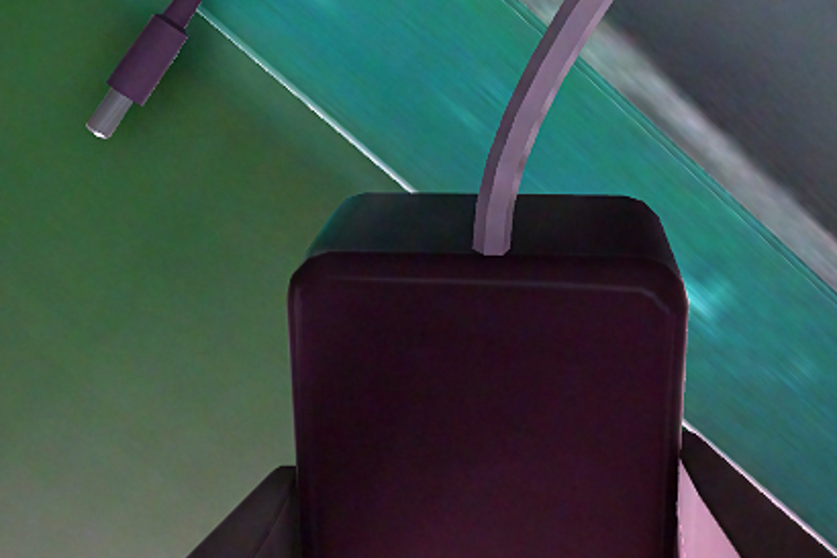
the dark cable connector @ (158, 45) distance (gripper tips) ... 13 cm
